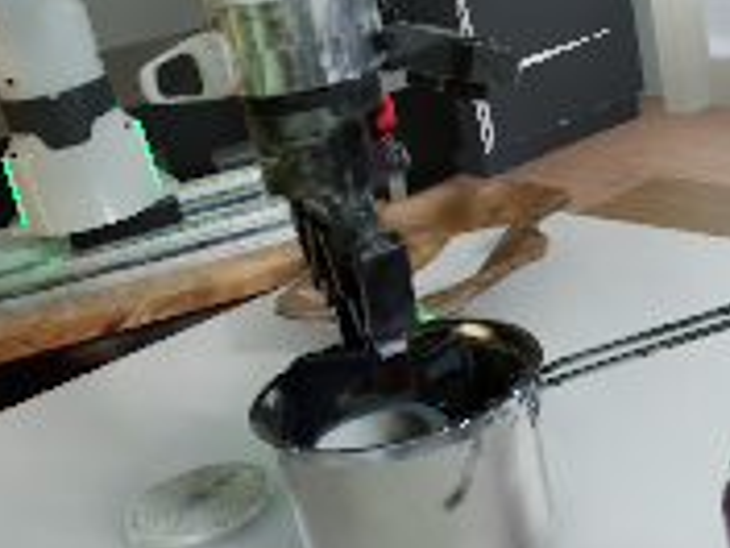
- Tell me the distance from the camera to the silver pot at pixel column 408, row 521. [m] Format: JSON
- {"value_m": 0.70}
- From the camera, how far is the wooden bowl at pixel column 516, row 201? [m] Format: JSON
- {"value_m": 1.24}
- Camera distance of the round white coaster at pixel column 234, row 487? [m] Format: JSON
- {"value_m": 0.90}
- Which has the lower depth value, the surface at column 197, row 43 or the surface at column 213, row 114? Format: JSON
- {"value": "surface at column 197, row 43"}
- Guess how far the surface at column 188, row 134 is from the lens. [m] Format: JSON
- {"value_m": 1.78}
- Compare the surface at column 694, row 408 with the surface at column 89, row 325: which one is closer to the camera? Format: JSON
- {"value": "surface at column 694, row 408"}
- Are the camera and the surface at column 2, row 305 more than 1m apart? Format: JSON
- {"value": true}
